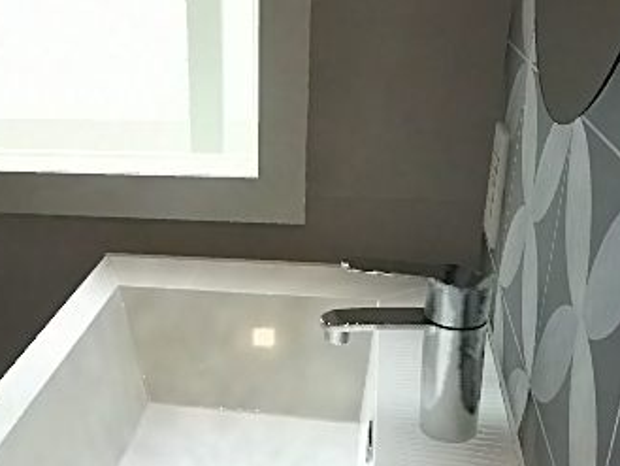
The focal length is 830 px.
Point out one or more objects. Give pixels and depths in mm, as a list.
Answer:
- tap [449,361]: 704 mm
- faucet handle [445,283]: 685 mm

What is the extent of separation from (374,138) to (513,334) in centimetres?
34.8

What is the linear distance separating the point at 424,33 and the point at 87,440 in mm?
600

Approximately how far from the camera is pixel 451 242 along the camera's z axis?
109.5 centimetres

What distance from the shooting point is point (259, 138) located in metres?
1.063

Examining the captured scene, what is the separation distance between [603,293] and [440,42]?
1.833 feet

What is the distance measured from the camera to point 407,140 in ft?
3.466

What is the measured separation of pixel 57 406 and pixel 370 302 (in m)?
0.402

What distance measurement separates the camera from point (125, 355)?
0.984 m

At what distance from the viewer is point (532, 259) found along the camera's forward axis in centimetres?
74.7

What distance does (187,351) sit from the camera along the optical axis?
1.011m

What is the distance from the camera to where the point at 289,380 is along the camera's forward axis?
0.996 meters

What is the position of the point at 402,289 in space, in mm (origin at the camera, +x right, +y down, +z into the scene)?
(111, 72, 1049)

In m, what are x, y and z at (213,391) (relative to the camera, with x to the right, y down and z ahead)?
(-0.118, 0.195, 0.996)

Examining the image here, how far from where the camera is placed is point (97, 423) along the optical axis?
86.1cm
